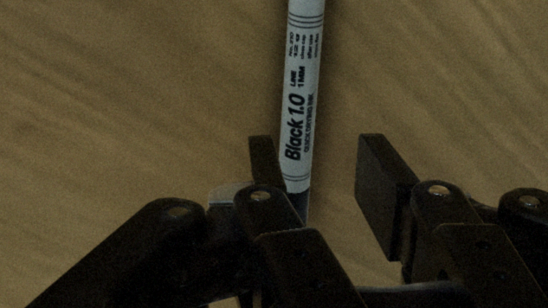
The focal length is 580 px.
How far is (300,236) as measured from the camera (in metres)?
0.104

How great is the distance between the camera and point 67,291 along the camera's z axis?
0.095 metres

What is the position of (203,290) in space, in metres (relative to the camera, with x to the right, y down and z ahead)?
(-0.015, 0.029, 0.123)

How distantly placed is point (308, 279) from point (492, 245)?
0.035 metres

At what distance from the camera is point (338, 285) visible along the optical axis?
3.60 inches

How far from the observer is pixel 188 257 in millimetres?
118

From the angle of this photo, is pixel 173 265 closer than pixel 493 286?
No

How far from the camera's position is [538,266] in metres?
0.130

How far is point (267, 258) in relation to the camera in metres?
0.099

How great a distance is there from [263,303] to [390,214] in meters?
0.052

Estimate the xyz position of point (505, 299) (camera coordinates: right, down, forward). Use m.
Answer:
(0.035, 0.022, 0.089)

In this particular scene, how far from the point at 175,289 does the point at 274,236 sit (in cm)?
3.2

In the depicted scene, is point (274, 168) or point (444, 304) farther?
point (274, 168)

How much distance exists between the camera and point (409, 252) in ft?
0.449

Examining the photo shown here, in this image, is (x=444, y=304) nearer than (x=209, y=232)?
Yes

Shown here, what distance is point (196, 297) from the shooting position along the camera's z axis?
0.403 ft

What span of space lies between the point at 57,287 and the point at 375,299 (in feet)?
0.176
